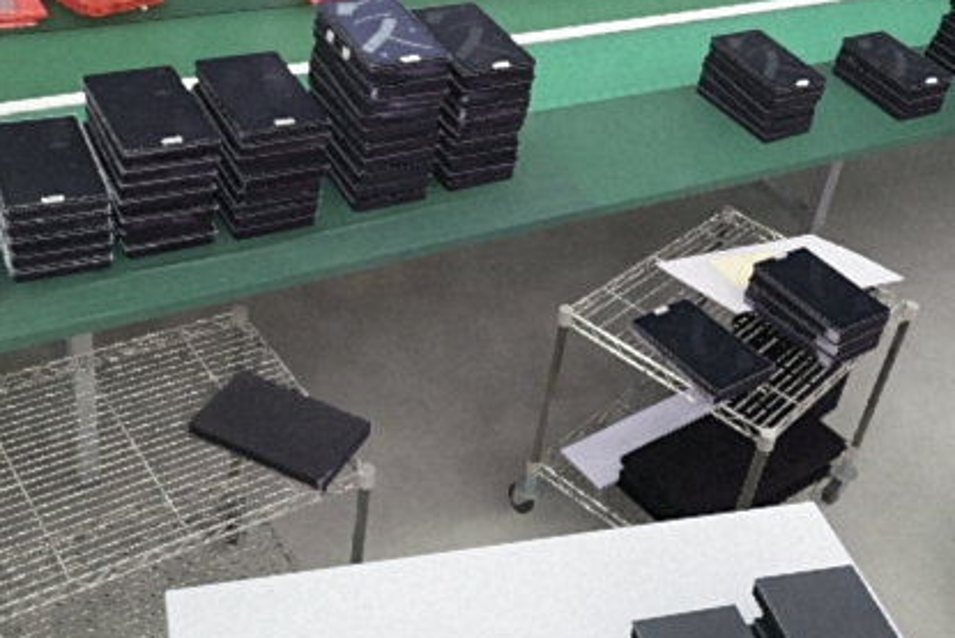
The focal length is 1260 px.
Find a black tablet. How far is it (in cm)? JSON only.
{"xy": [42, 169], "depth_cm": 200.7}
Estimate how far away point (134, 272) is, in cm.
208.7
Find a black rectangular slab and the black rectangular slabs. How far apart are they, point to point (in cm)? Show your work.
Black rectangular slab: pixel (279, 431), depth ≈ 201.0 cm
Black rectangular slabs: pixel (857, 316), depth ≈ 240.2 cm
Difference across the image ≈ 104.5 cm
Depth difference = 240.2 − 201.0 = 39.2 cm
Total distance = √(difference across the image² + depth difference²) = √(104.5² + 39.2²) = 111.6 cm
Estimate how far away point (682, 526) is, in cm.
197.1
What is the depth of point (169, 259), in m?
2.13
